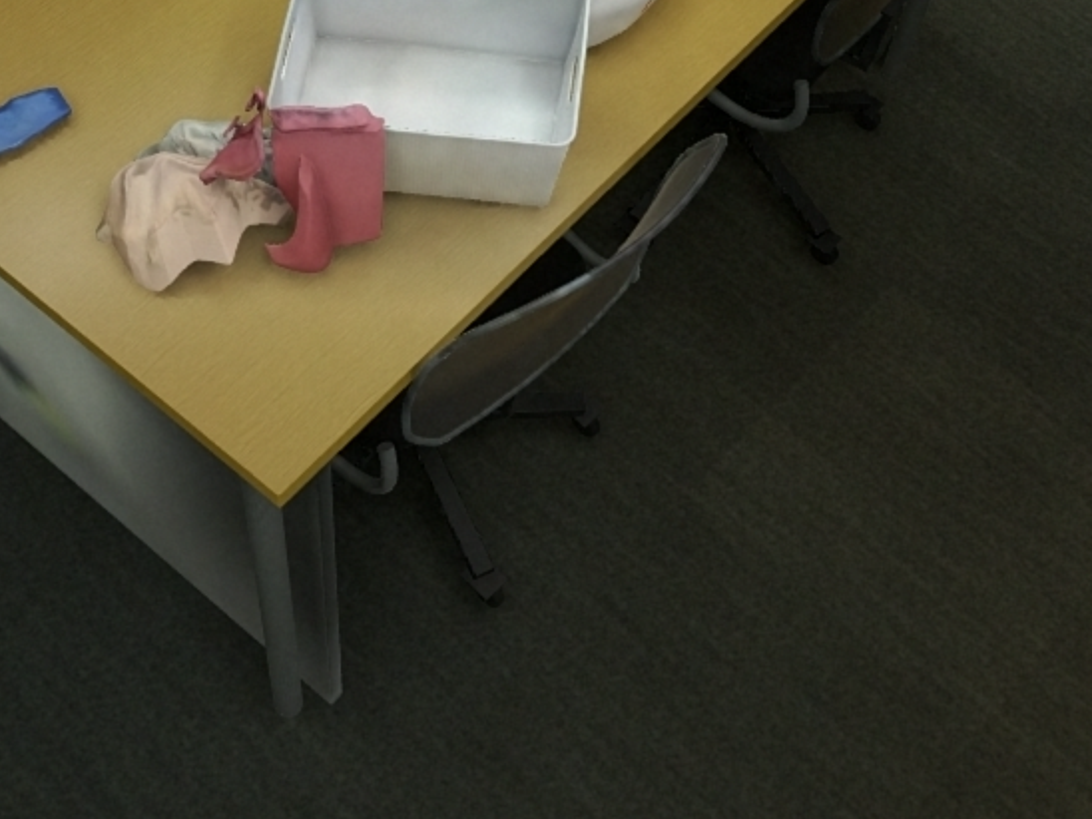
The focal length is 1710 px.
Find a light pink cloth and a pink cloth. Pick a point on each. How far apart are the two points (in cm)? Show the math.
Light pink cloth: at (138, 214), depth ≈ 207.2 cm
Pink cloth: at (327, 178), depth ≈ 206.9 cm
Difference in the image plane ≈ 23.3 cm
Depth difference = 207.2 - 206.9 = 0.3 cm
Total distance = √(difference in the image plane² + depth difference²) = √(23.3² + 0.3²) = 23.3 cm
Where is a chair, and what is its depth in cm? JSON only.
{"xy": [784, 70], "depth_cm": 284.1}
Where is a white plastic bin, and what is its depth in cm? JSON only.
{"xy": [493, 66], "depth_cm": 233.0}
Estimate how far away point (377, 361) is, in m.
2.044
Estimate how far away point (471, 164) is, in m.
2.112
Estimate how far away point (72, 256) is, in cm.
208.6
